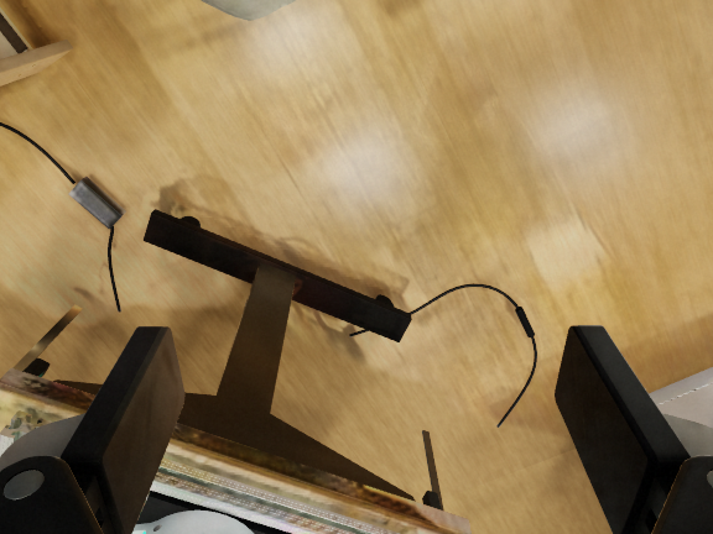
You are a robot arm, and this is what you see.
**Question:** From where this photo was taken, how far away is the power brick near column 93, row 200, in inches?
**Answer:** about 49 inches

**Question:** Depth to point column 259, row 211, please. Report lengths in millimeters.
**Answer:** about 1291 millimeters

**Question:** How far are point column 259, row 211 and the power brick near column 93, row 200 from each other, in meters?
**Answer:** about 0.37 meters

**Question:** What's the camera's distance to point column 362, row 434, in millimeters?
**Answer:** about 1575 millimeters

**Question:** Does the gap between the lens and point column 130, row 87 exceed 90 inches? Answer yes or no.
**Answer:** no

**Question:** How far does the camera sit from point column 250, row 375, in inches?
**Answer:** about 34 inches

